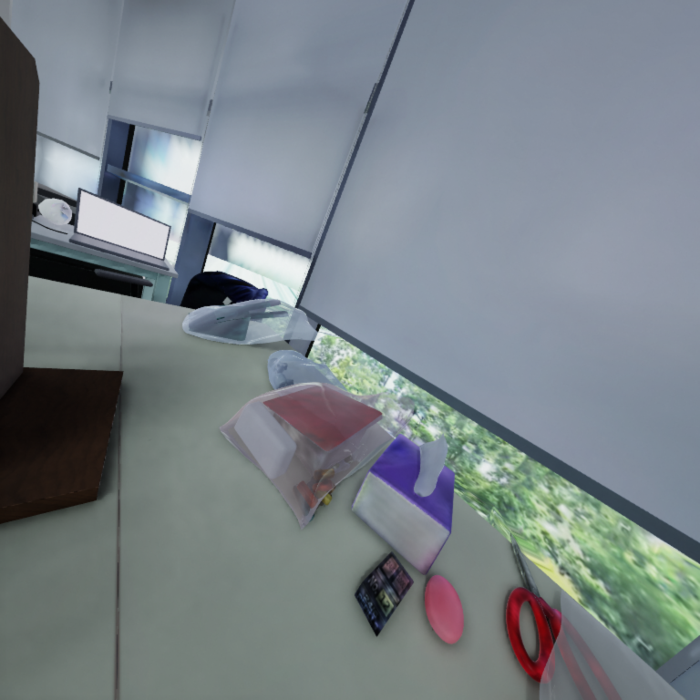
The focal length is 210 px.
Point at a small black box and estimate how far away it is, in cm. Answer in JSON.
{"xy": [383, 603], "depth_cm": 17.6}
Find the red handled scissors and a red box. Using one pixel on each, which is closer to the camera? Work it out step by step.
Red handled scissors: at (535, 672), depth ~ 18.3 cm
Red box: at (288, 435), depth ~ 24.2 cm
Compare the depths: 18.3 < 24.2
Answer: red handled scissors
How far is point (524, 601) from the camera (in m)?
0.239
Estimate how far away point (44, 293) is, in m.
0.412
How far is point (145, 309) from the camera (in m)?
0.525
